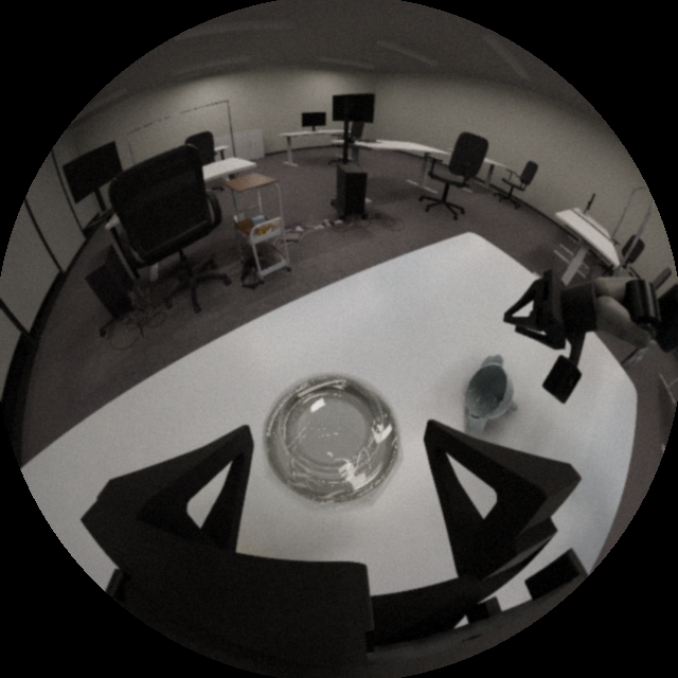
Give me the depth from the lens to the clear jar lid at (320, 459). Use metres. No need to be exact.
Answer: 0.11
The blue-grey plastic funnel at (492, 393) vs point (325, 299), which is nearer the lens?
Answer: blue-grey plastic funnel at (492, 393)
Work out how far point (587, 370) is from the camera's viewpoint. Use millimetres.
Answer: 339
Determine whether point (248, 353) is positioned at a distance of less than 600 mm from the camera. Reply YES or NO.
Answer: YES.
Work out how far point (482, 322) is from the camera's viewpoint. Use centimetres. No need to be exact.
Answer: 41
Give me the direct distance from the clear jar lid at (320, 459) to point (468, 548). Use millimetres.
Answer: 84
